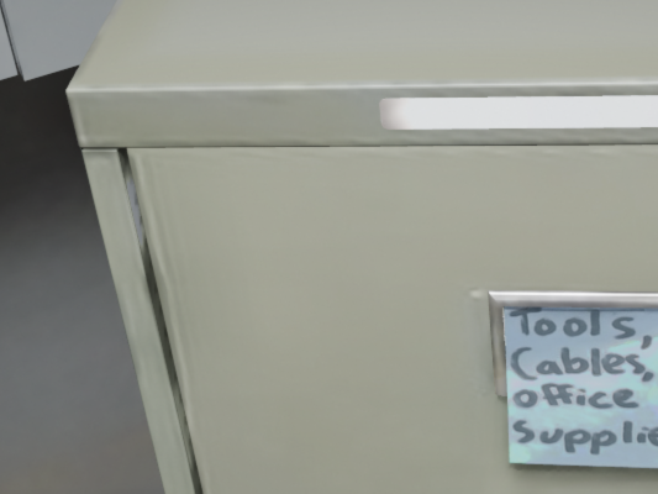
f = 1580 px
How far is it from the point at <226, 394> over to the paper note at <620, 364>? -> Around 163mm, point to point.
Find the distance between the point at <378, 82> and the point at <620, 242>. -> My estimate is 108mm.
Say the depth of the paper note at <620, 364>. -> The camera is 611mm from the paper note at <620, 364>.
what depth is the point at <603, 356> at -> Depth: 611mm.
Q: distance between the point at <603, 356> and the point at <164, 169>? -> I'd say 182mm.
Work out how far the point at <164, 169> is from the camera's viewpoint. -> About 594mm.
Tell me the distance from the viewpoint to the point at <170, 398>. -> 665mm.
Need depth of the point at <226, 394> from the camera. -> It's 659mm away.
